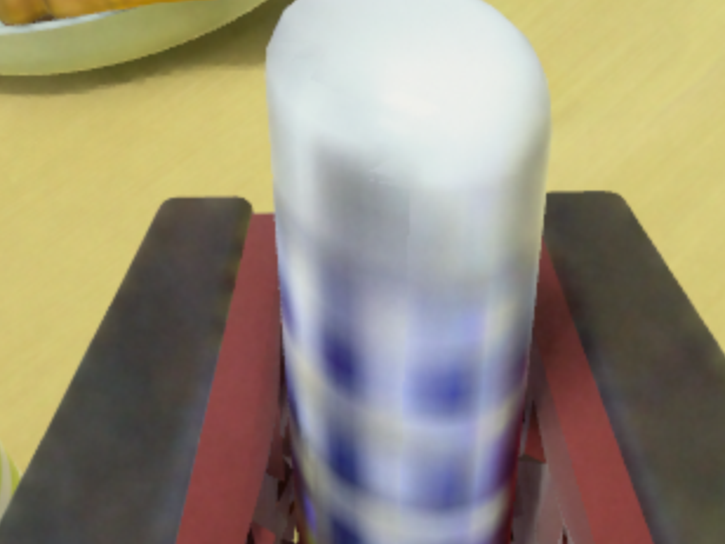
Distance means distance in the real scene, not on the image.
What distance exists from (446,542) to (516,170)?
18 mm

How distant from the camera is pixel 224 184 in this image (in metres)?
0.365

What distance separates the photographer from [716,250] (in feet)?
1.005

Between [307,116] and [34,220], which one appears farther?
[34,220]

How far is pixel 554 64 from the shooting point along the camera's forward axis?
37.8 centimetres

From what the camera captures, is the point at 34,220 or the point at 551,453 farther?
the point at 34,220

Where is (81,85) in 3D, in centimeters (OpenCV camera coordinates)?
(-10.4, -6.8, 42.2)

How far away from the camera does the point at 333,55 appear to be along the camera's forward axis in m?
0.041

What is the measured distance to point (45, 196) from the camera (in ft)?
1.240

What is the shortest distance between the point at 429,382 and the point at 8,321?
312mm

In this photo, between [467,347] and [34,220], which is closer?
[467,347]

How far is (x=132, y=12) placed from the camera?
39.2 centimetres

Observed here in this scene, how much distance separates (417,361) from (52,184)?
35.5 centimetres

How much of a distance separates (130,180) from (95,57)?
0.058m

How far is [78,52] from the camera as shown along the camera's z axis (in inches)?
15.85

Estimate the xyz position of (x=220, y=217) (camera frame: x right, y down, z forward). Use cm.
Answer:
(-0.8, -0.3, 6.4)

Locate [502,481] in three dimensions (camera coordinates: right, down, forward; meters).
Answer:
(0.006, 0.009, 0.049)

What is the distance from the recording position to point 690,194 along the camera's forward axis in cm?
32.3

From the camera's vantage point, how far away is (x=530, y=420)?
0.050 metres
